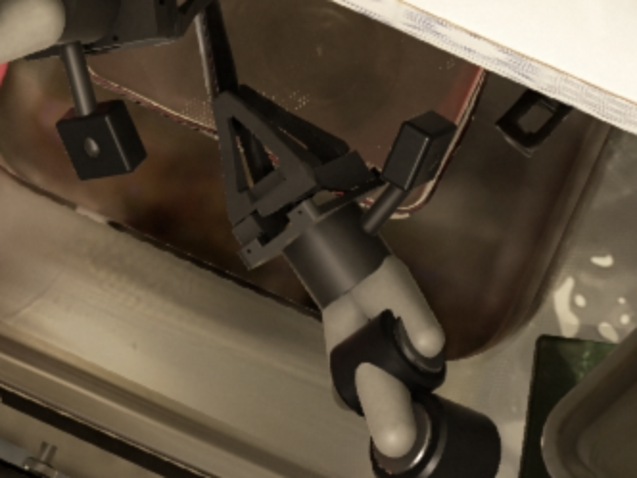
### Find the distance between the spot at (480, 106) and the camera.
The camera is 308 centimetres from the spot at (480, 106).

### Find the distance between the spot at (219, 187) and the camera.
The camera is 307 centimetres from the spot at (219, 187).

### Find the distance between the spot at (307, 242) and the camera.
The camera is 278 centimetres from the spot at (307, 242).

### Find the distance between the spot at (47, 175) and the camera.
The camera is 306 centimetres from the spot at (47, 175).

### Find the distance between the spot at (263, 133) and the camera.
The camera is 279 centimetres from the spot at (263, 133).

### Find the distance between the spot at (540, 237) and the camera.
The camera is 305 centimetres from the spot at (540, 237).

